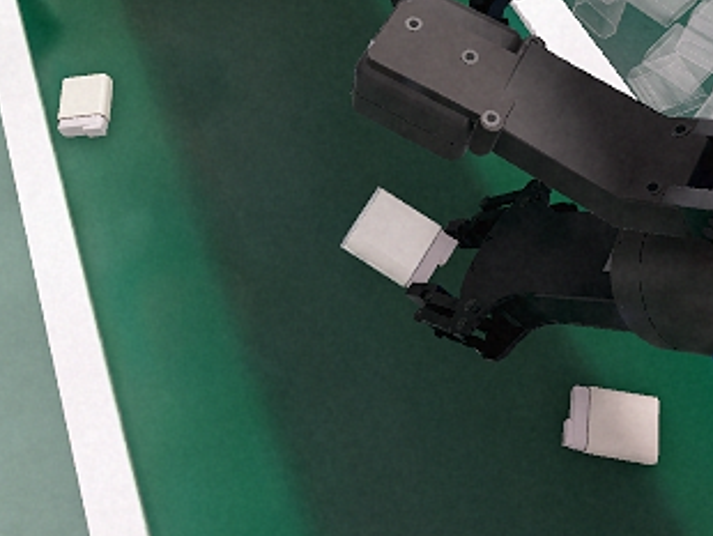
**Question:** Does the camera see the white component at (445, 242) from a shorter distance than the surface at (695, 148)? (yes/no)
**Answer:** no

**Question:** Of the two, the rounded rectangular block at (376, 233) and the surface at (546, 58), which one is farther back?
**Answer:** the rounded rectangular block at (376, 233)

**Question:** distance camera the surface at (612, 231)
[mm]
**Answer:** 261 mm

